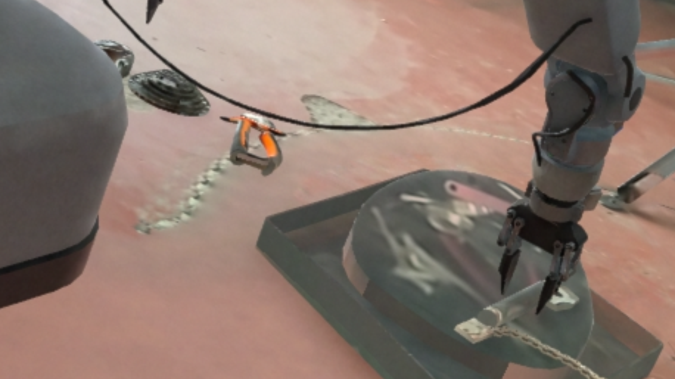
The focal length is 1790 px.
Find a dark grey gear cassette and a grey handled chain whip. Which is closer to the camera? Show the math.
Dark grey gear cassette: at (180, 95), depth ≈ 239.3 cm
Grey handled chain whip: at (507, 311), depth ≈ 201.1 cm
Comparison: 201.1 < 239.3
Answer: grey handled chain whip
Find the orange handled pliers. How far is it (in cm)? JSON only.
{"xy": [271, 164], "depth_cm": 228.7}
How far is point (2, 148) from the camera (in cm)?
152.9
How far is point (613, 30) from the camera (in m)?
1.724
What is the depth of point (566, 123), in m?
1.848
